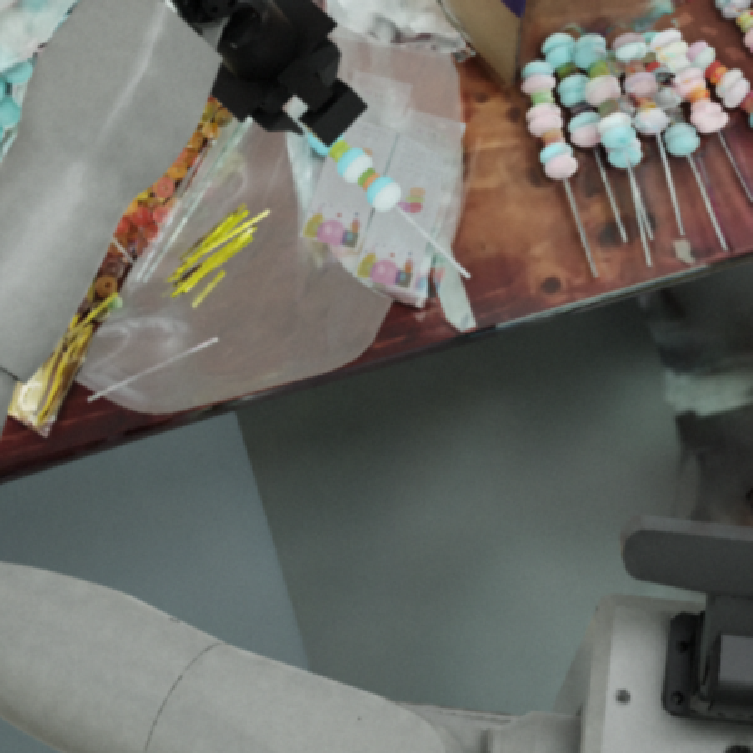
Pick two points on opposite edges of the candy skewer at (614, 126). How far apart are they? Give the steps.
True span ~ 17.9 cm
Opposite edges: (584, 37), (653, 239)
Span in pixels = sqrt((653 - 584)**2 + (239 - 37)**2) = 213 px
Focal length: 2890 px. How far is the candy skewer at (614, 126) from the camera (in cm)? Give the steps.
Distance from the camera = focal length * true span / span in pixels = 2890 * 17.9 / 213 = 242.9 cm
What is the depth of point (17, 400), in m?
2.289
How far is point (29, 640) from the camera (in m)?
1.894
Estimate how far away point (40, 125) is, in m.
2.016
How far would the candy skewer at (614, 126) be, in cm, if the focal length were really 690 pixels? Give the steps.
Distance from the camera = focal length * true span / span in pixels = 690 * 17.9 / 213 = 58.0 cm
